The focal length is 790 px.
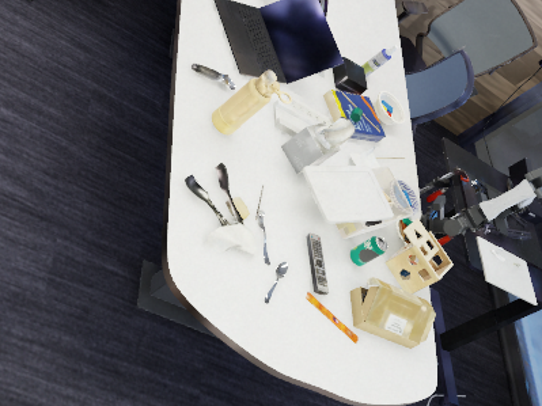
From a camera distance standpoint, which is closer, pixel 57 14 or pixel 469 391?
pixel 57 14

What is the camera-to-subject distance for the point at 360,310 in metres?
2.438

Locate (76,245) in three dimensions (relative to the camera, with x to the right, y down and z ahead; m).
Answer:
(-0.700, 0.151, 2.827)

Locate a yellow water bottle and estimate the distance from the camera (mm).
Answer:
(237, 105), 2373 mm

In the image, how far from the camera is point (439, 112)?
11.442ft

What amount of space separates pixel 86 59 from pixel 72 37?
113 millimetres

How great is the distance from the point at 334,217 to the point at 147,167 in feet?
3.597

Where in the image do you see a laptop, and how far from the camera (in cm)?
(285, 31), 288.0 cm

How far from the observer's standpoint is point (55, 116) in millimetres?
3040

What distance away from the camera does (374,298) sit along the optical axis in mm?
2418

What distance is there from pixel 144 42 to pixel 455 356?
222.0 centimetres

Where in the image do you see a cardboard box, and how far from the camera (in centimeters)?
(385, 318), 245.4 centimeters

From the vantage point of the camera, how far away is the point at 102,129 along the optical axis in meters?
3.177

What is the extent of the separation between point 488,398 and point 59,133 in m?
2.559

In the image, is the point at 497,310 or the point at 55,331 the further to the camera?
the point at 497,310

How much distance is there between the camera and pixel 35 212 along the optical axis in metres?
2.774

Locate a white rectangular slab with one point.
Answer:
(497, 265)

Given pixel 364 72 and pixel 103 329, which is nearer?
pixel 103 329

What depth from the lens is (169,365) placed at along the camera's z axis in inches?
112.40

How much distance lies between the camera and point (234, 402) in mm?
2978

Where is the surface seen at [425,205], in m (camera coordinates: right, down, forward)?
(0.906, 0.014, 4.624)
